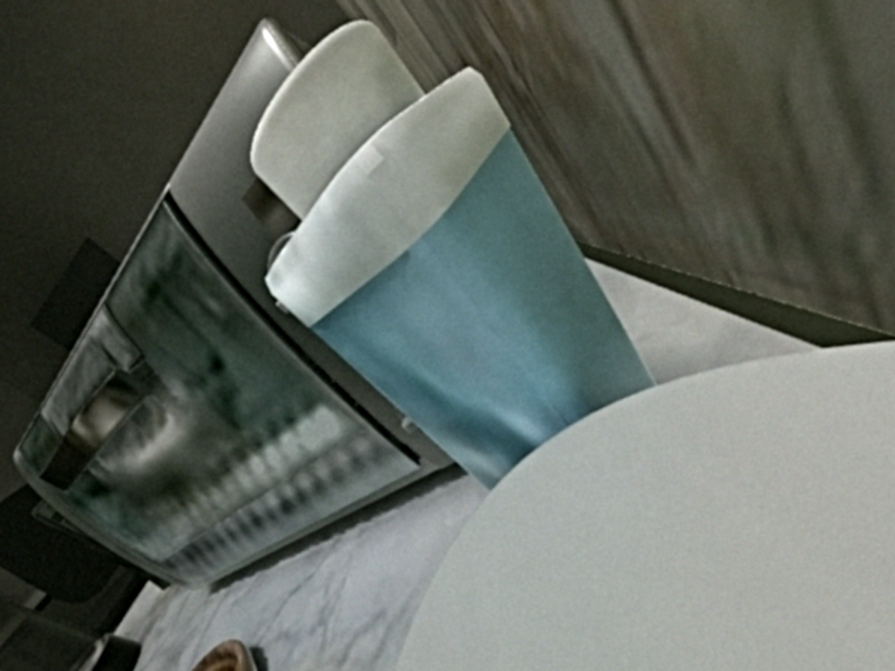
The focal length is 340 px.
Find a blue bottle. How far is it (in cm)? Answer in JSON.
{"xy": [511, 294], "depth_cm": 6.5}
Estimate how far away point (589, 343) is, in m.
0.084
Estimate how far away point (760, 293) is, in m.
0.151
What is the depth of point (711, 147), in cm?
12.0
